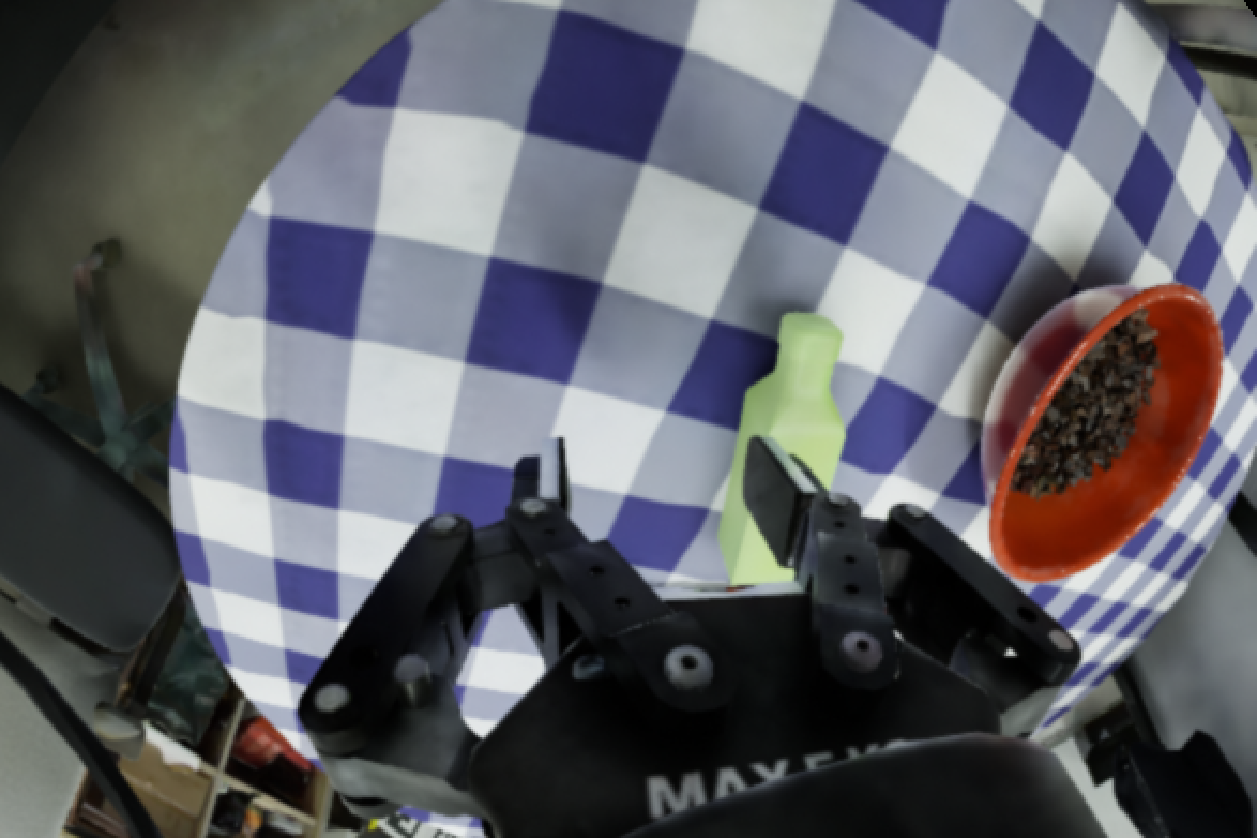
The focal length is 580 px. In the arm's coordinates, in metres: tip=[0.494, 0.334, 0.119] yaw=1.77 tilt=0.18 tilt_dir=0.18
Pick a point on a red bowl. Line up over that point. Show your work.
Red bowl: at (1157, 449)
Going straight down, the gripper lands at: (634, 372)
Error right in the picture ≈ 0.292 m
Error up in the picture ≈ -0.004 m
Picture right, in the arm's axes = (cos(yaw), sin(yaw)) = (cos(1.77), sin(1.77)) = (-0.198, 0.980)
Picture up, in the arm's axes = (-sin(yaw), cos(yaw)) = (-0.980, -0.198)
Move = error right × picture right + error up × picture up = 0.292 × (-0.198, 0.980) + (-0.004) × (-0.980, -0.198) = (-0.054, 0.287) m
Goal = tip + move = (0.494, 0.334) + (-0.054, 0.287) = (0.440, 0.621) m
Distance to move = √((-0.054)² + 0.287²) = 0.292 m
Lined up to begin with (within 0.02 m)? 0.292 ≥ 0.02, so no
